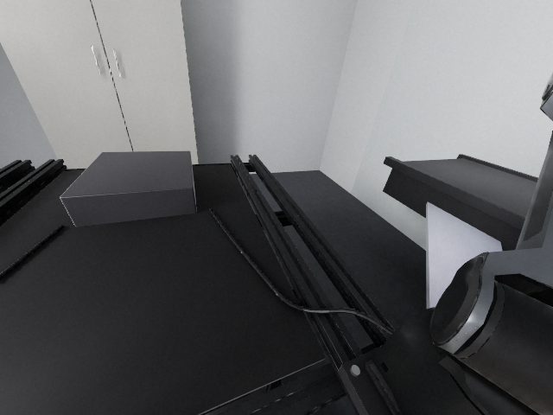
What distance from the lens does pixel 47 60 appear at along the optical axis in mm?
1140

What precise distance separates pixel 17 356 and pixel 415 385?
1.355 feet

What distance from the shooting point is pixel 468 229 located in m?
0.784

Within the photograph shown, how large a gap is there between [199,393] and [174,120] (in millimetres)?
1682

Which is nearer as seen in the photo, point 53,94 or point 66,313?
point 66,313

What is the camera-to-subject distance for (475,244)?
708 mm

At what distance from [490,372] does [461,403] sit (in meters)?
0.038

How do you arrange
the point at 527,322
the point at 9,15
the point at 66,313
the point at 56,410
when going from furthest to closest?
1. the point at 9,15
2. the point at 66,313
3. the point at 56,410
4. the point at 527,322

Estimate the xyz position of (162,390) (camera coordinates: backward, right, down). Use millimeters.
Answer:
(-217, -121, 195)

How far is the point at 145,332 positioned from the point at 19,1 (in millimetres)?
1781

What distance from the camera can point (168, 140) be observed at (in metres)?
1.562

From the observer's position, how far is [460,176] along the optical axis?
98.1cm

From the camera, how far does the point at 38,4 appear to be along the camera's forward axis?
1033 mm

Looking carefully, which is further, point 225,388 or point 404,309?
point 404,309

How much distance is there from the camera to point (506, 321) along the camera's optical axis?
11.6 centimetres

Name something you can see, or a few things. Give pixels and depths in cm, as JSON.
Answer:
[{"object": "wire", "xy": [334, 310], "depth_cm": 26.5}]

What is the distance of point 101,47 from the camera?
1.187 m

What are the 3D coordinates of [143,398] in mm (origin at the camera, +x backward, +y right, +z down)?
(-211, -138, 197)
